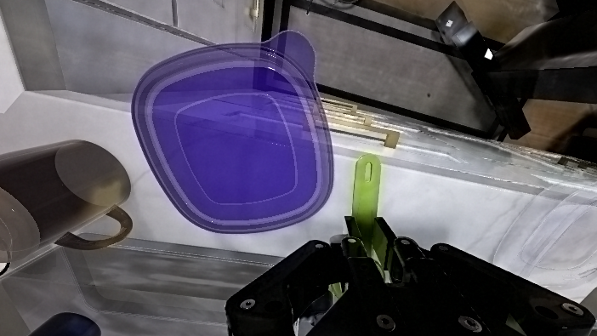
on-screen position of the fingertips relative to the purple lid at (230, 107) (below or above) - below
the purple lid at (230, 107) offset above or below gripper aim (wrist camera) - up by 8.9 cm
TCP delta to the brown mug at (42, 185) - left by 23.0 cm, up by 3.3 cm, forward by 0.5 cm
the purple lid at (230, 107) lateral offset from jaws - left by 10.9 cm
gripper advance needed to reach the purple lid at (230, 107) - 5.6 cm
